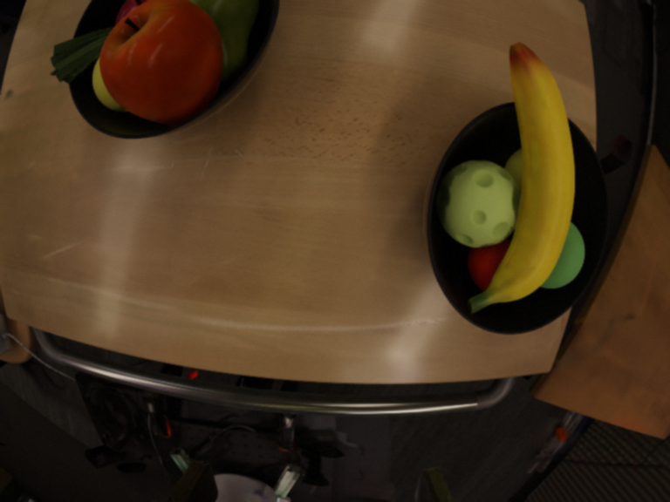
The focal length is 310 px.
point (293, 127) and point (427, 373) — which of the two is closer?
point (293, 127)

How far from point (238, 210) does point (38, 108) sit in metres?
0.276

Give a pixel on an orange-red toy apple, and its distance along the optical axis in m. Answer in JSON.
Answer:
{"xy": [165, 58], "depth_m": 0.120}

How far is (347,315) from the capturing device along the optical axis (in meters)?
0.265

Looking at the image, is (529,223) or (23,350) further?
(23,350)

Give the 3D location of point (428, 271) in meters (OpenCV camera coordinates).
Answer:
(0.080, 0.018, 0.261)

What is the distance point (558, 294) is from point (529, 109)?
0.518 ft

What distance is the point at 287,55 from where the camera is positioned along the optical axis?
21.9cm

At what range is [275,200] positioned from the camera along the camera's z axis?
0.798 ft

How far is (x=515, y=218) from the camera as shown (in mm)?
189

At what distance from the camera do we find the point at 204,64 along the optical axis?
14.0 cm

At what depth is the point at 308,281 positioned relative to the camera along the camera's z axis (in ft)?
0.846

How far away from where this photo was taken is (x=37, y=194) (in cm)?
22.8

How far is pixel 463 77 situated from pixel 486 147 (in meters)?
0.066

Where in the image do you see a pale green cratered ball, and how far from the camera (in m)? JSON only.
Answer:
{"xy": [478, 211], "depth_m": 0.188}

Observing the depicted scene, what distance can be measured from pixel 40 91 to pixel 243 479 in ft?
2.072

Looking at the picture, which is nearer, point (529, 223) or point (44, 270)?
point (529, 223)

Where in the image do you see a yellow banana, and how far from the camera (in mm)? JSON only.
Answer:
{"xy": [523, 276], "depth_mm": 181}

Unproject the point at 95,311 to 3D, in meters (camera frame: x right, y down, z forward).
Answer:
(-0.248, 0.063, 0.257)

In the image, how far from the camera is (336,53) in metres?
0.220

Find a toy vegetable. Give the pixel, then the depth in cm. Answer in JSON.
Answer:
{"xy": [85, 53], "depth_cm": 14.6}
